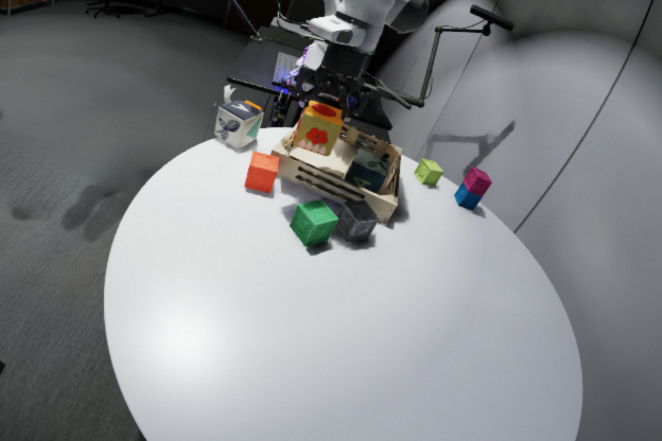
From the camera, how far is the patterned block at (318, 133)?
about 61.0 centimeters
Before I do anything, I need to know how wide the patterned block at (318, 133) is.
about 8.2 centimeters
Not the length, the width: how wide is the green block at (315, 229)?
about 7.4 centimeters
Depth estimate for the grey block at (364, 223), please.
about 58.8 centimeters
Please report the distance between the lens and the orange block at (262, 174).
about 60.9 centimeters
